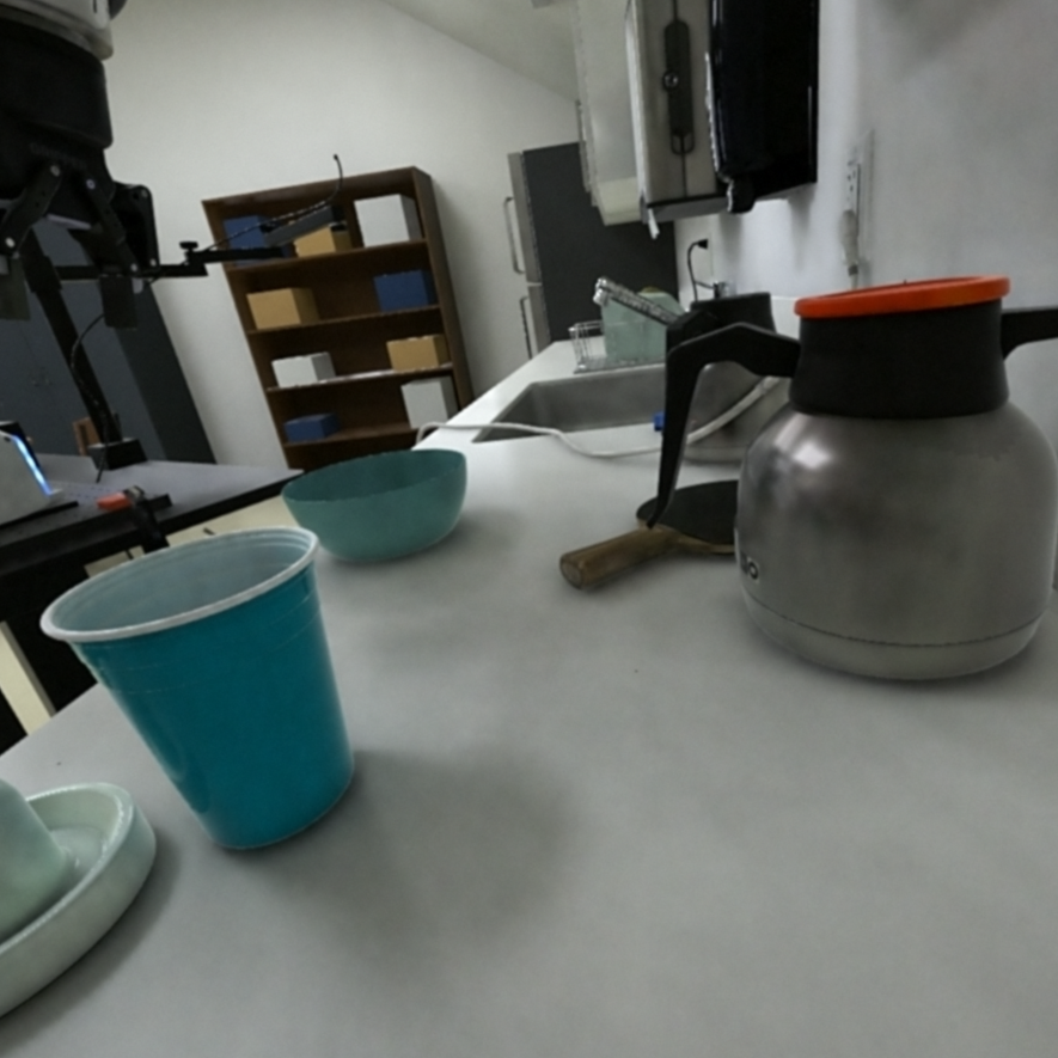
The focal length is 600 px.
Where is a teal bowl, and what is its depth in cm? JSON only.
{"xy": [370, 497], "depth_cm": 49.8}
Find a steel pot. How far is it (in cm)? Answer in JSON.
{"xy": [894, 432], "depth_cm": 27.5}
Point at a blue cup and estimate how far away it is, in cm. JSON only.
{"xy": [265, 748], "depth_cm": 23.7}
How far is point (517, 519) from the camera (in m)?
0.602
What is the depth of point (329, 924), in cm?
21.9
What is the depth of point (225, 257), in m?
1.195
